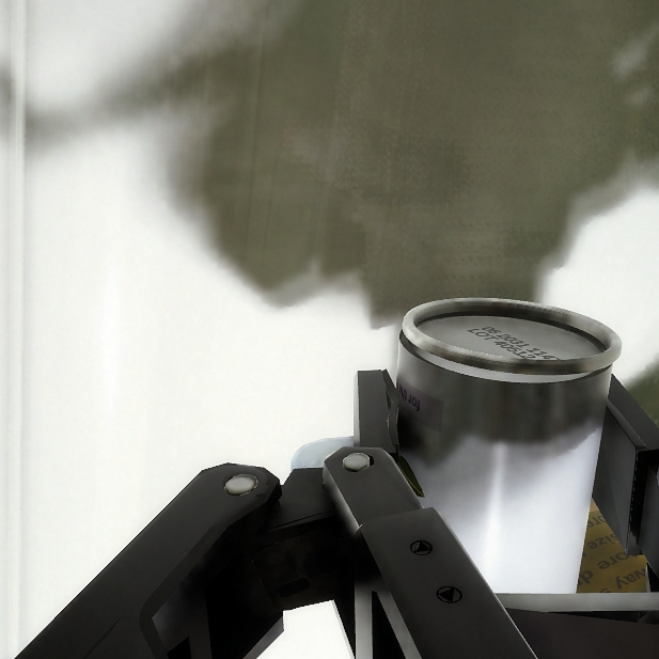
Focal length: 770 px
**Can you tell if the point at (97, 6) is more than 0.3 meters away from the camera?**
no

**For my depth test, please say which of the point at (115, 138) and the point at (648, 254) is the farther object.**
point at (648, 254)

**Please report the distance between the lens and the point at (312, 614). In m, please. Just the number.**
0.235

